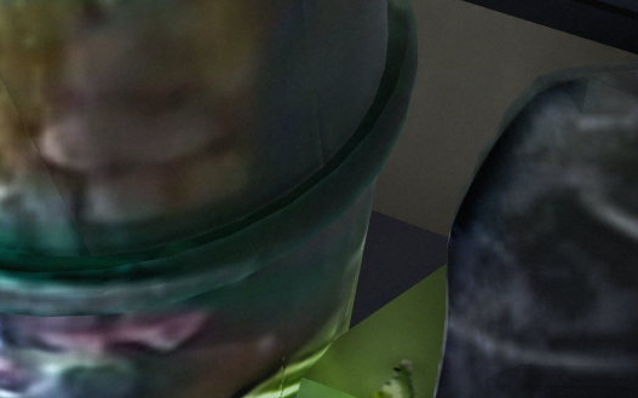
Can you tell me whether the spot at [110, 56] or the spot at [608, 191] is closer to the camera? The spot at [110, 56].
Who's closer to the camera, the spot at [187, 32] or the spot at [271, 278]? The spot at [187, 32].
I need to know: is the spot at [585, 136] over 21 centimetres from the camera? Yes.
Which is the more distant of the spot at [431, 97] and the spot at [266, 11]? The spot at [431, 97].
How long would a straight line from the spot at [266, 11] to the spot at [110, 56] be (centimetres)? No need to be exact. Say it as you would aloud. Three centimetres.
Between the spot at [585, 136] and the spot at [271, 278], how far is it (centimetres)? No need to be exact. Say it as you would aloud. Seven centimetres.
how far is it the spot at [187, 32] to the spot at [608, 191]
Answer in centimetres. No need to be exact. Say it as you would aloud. Twelve centimetres.
